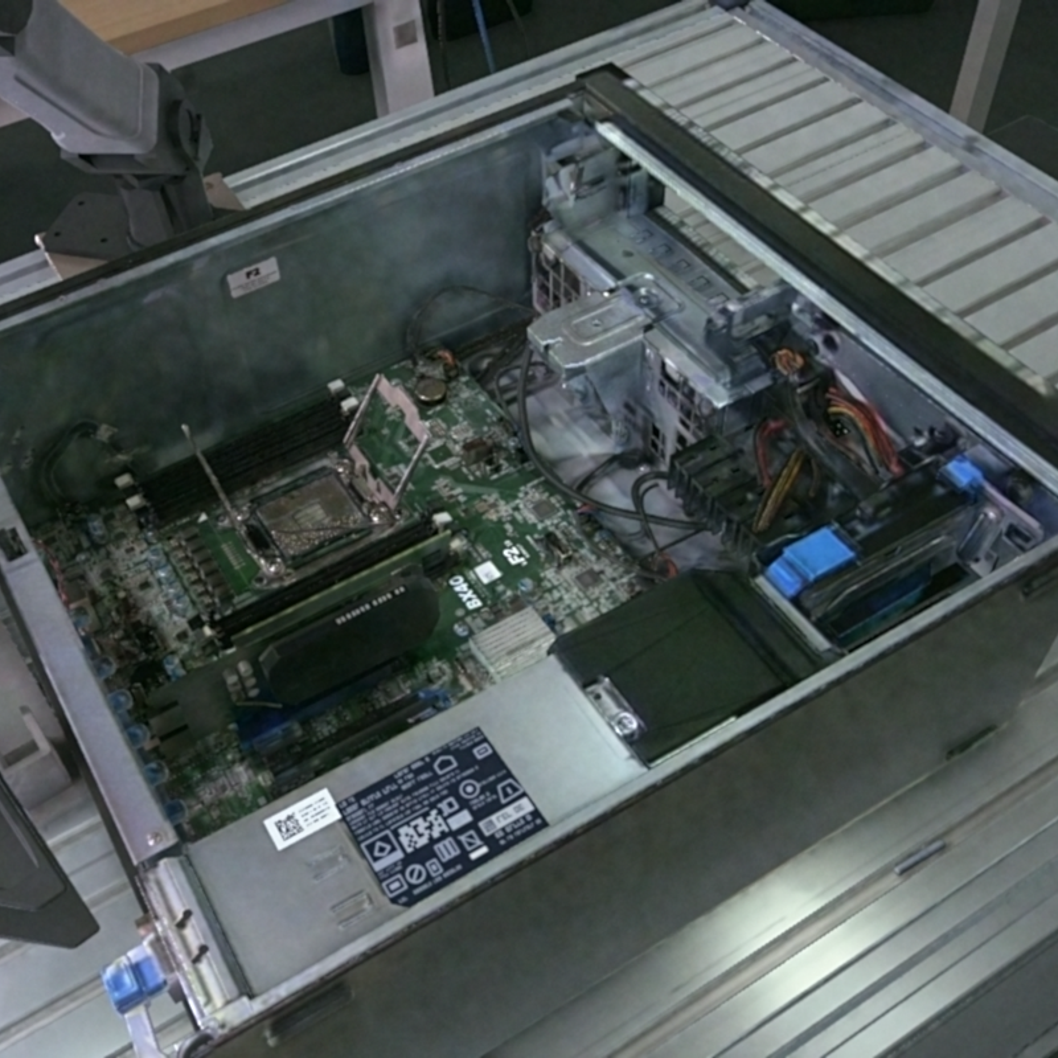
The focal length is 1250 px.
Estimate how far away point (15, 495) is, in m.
0.751
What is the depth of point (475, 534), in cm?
73.8
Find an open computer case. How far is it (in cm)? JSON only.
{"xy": [242, 638], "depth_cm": 66.5}
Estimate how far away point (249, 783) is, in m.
0.642
